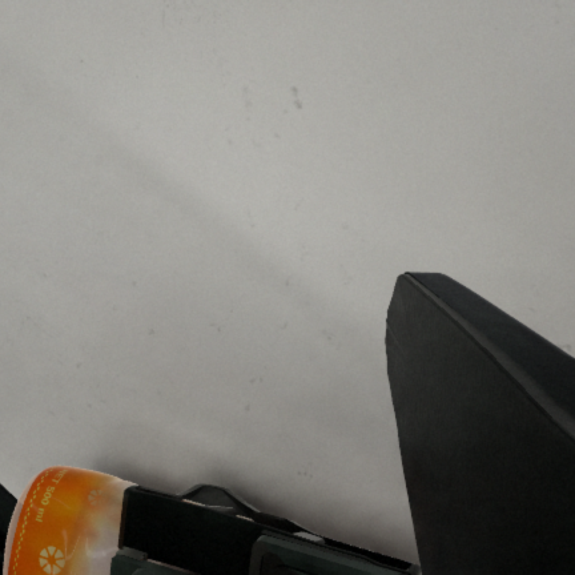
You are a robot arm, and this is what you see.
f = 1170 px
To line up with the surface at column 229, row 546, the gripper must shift right.
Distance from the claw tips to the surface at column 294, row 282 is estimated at 12 inches.
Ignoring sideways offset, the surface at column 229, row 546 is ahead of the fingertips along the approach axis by 2 inches.
